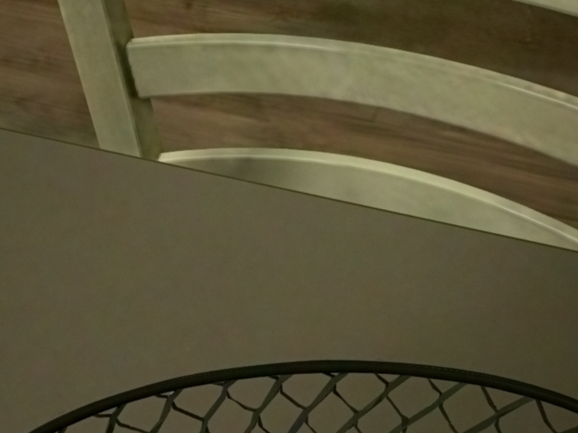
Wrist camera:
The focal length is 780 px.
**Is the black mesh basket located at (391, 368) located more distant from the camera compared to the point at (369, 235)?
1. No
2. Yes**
1

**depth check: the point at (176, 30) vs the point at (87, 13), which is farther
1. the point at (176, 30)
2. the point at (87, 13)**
1

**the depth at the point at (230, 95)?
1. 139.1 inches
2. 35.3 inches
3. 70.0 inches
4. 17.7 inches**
3

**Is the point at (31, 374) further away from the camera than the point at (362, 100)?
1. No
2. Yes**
1

